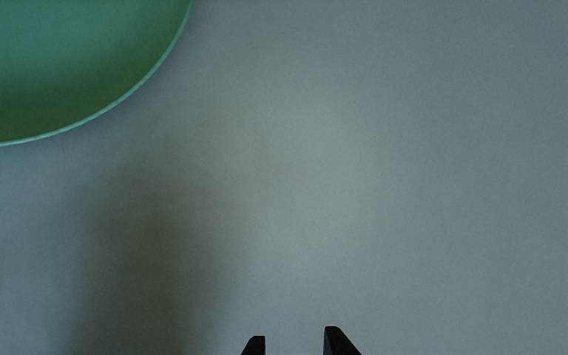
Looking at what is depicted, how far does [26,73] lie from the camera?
0.722 ft

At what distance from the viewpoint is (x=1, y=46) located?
0.219 m

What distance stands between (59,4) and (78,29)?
15 millimetres

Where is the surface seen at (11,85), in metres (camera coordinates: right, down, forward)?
(-0.125, -0.042, 0.217)

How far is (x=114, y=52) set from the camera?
227mm

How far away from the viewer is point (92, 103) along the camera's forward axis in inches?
8.34

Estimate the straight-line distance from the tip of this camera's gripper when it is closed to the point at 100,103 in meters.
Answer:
0.150

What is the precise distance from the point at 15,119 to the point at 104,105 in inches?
1.58

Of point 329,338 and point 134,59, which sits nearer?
point 329,338

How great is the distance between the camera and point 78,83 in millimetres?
221

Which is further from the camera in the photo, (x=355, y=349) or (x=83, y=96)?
(x=83, y=96)

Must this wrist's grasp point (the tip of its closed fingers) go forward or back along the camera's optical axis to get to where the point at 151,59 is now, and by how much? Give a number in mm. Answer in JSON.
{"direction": "forward", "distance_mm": 108}

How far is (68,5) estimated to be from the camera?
227mm

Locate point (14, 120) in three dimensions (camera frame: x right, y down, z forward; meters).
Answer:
(-0.118, -0.025, 0.207)

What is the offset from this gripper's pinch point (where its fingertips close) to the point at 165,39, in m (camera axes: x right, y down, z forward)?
(-0.057, -0.104, 0.110)

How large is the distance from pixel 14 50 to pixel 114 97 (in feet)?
0.186

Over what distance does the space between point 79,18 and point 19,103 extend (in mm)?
50

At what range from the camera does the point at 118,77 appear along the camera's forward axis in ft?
0.719

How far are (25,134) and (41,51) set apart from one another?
4.8 cm

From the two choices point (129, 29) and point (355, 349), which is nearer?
point (355, 349)

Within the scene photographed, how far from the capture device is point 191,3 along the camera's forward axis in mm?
218

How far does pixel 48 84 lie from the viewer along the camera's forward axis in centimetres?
22.0

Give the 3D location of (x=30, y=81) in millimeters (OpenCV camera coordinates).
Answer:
(-118, -44, 220)
